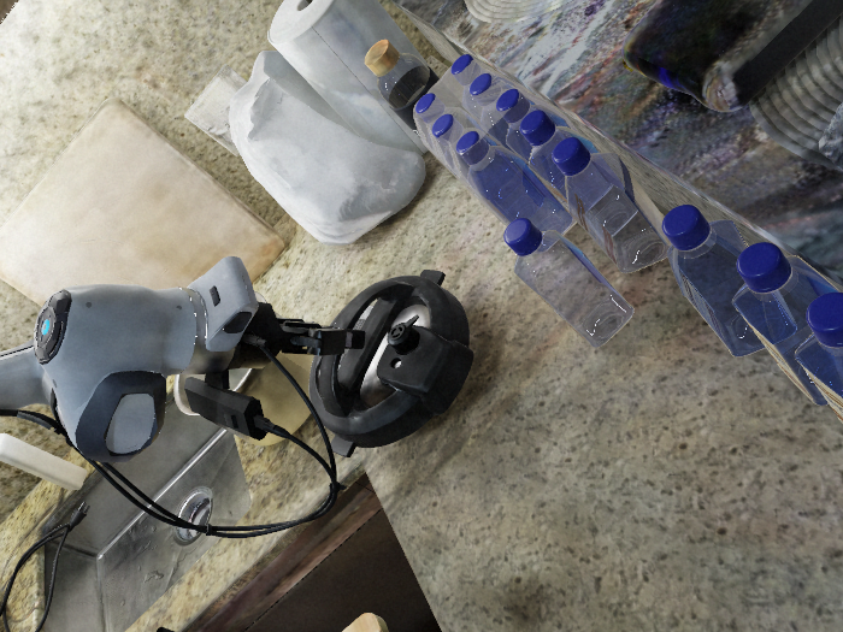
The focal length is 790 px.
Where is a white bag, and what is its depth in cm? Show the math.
Pixel: (313, 166)
Edge pixels: (232, 97), (392, 214)
Span in the image = √((392 − 232)² + (214 − 97)²) = 198 px
True span ≈ 29.2 cm
Depth = focal length × true span / span in the image = 790 × 29.2 / 198 = 116.5 cm
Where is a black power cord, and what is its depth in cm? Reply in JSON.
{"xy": [80, 513], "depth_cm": 147.4}
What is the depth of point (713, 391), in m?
0.742
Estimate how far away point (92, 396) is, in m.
0.737
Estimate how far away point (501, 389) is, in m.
0.919
